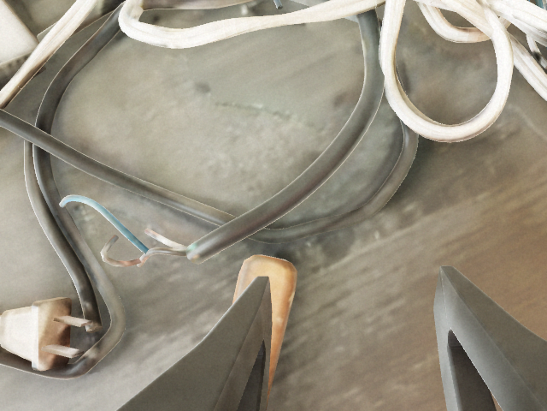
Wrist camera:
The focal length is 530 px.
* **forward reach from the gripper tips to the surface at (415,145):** 11.0 cm
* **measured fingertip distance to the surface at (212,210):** 11.9 cm
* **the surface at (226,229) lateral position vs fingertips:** left: 4.2 cm
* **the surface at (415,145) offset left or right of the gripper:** right: 3.2 cm
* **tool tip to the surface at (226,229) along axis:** 5.5 cm
